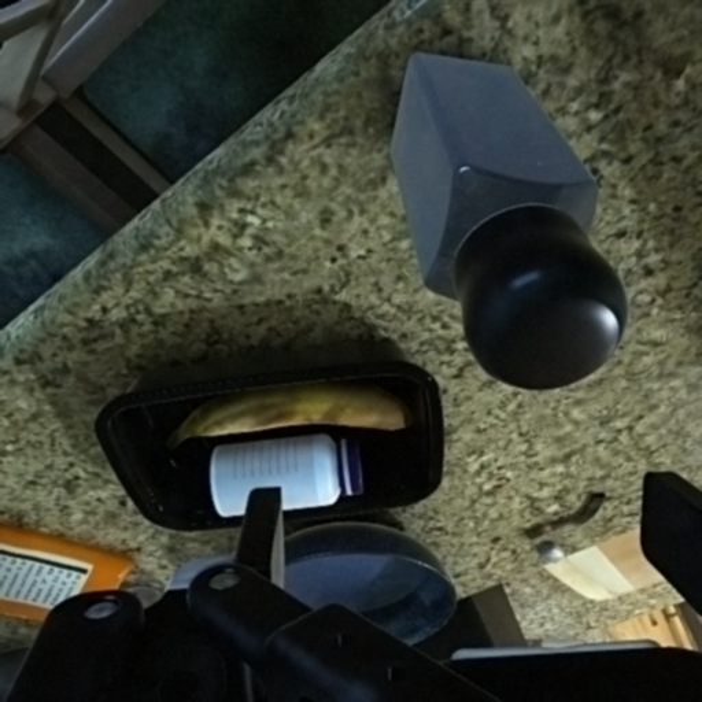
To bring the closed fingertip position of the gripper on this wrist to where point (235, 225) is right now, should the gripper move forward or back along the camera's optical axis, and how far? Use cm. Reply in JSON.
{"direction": "forward", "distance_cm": 18.7}

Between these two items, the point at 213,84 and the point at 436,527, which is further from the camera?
the point at 213,84

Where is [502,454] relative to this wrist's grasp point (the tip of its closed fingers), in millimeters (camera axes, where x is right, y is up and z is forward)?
(94, -45, 340)

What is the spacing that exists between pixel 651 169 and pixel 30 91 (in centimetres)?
50.1

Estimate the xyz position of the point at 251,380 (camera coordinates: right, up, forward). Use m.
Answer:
(-0.058, -0.017, 0.374)

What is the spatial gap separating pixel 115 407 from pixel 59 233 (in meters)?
0.43

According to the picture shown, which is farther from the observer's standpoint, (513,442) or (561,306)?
(513,442)

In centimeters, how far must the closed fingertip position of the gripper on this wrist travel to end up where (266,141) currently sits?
22.5

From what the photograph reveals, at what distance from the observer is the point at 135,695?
3.80 inches

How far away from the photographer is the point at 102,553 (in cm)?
55.4

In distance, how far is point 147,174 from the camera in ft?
2.29

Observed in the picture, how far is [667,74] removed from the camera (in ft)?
1.03

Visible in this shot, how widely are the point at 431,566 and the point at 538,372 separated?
0.35 metres

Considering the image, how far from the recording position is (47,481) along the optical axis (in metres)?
0.49

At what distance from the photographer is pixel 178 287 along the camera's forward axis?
37.8cm

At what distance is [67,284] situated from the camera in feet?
1.27

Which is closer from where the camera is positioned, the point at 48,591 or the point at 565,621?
the point at 48,591

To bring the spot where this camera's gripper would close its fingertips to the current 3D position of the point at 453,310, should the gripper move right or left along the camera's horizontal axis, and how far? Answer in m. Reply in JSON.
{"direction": "right", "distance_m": 0.038}

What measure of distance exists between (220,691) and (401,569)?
1.703ft

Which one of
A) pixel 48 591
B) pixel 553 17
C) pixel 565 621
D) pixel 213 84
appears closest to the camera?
pixel 553 17

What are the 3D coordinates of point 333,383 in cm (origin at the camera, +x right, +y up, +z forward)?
(-1.1, -2.1, 41.8)

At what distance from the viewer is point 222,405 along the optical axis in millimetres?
417

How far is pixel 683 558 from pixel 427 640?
2.168ft

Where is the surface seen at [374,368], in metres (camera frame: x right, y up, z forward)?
(0.014, -0.010, 0.373)

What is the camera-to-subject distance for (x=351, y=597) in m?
0.62

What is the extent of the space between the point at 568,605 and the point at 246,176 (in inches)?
33.64

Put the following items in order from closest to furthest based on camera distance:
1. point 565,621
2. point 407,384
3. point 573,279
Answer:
point 573,279, point 407,384, point 565,621
